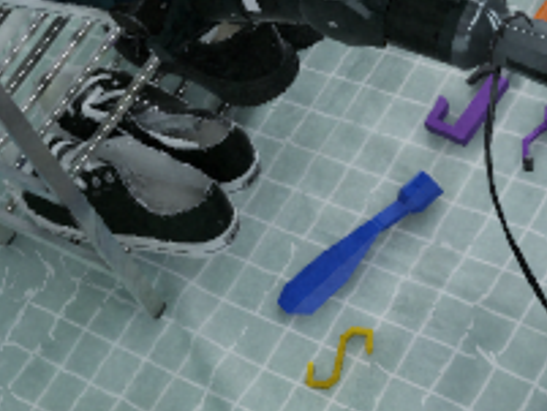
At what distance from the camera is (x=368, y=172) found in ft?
5.024

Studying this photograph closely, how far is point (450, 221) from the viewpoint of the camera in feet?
4.838

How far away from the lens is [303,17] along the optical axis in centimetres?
103.9

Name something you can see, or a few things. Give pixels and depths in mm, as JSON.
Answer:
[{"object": "purple hooked stick", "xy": [444, 129], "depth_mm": 1517}, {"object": "shoehorn blade", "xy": [300, 287], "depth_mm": 1467}]

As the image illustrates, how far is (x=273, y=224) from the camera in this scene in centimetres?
152.7

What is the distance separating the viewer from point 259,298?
1.486 m
